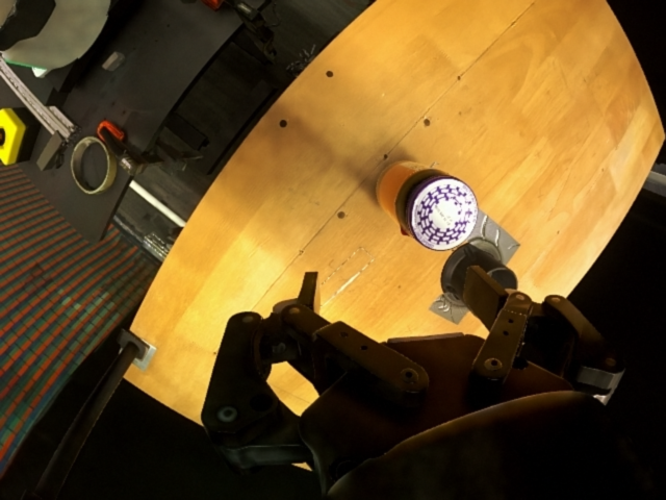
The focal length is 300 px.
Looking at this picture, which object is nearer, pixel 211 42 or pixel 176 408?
pixel 211 42

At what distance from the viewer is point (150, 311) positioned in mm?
399

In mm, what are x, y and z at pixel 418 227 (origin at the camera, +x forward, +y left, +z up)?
(238, -71, 19)

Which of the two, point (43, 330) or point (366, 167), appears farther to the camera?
point (43, 330)

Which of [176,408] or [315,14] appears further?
[315,14]

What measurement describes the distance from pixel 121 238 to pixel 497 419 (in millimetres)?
1340

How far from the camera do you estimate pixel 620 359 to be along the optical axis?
6.4 cm

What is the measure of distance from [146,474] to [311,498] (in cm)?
39.8

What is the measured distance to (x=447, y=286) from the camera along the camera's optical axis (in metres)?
0.406

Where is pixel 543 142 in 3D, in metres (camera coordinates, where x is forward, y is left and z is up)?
(0.341, -0.314, 0.160)

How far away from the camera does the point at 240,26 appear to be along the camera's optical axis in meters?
0.287

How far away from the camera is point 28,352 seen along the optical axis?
1.384 ft

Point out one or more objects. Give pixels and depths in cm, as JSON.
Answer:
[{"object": "tape roll", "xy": [77, 154], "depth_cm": 30.4}]

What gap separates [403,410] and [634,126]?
700 mm

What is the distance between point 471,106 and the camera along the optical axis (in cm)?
32.2

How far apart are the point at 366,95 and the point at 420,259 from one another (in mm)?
227

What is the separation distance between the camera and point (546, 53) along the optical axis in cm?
29.0

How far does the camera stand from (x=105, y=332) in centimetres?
68.1
